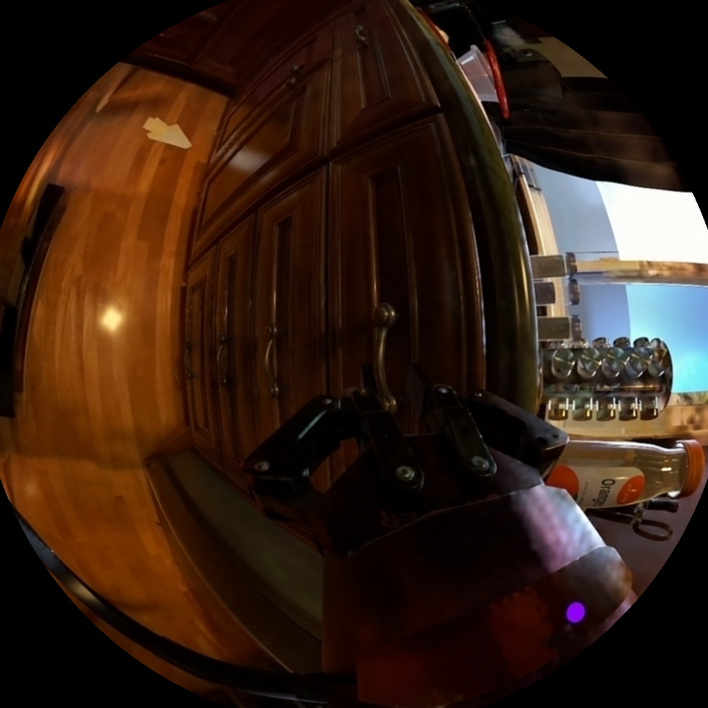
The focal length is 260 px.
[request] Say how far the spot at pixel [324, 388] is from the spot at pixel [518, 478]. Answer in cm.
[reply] ~23.0 centimeters
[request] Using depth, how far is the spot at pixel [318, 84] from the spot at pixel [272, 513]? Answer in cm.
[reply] ~59.9 centimeters
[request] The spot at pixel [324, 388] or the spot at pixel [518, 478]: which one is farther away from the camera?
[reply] the spot at pixel [324, 388]
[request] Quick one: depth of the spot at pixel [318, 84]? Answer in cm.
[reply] ~28.8 centimeters
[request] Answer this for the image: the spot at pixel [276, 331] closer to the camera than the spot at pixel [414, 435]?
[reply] no
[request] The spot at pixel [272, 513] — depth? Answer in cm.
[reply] ~8.0 centimeters
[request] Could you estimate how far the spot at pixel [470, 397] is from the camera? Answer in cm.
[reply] ~12.0 centimeters
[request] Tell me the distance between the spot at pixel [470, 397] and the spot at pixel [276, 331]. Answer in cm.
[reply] ~25.1 centimeters
